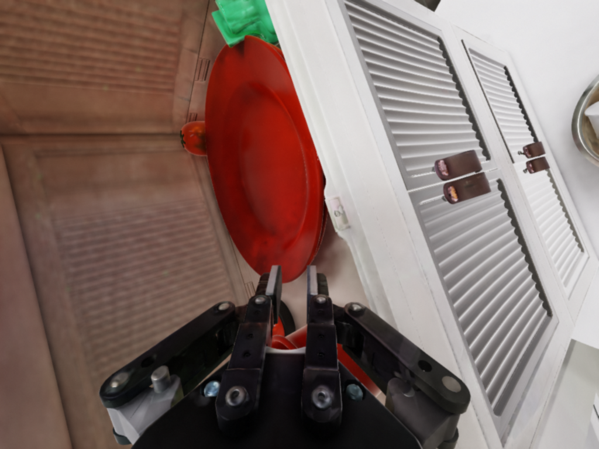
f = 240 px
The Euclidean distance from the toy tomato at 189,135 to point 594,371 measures 56.1 inches.
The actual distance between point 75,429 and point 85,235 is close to 8.5 inches.
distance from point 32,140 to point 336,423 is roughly 17.4 inches
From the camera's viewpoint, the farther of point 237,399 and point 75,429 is point 75,429.
